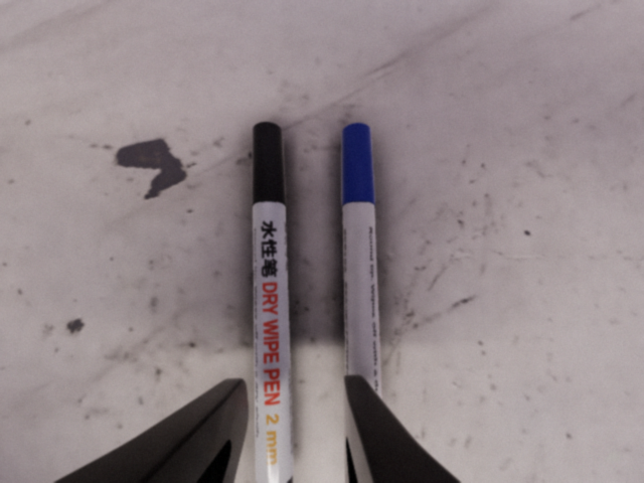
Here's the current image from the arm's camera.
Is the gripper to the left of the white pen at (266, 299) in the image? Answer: No.
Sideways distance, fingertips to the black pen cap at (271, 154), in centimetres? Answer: 1.2 centimetres to the left.
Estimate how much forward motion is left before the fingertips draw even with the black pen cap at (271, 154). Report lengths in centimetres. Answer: 4.3 centimetres.
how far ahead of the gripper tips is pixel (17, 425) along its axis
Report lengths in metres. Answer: 0.019 metres.
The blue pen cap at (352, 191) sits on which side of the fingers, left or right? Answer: Right.
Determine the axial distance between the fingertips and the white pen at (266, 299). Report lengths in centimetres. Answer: 2.4 centimetres.
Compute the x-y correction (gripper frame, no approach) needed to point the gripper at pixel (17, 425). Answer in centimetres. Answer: 10.5 centimetres to the left / 2.7 centimetres down.
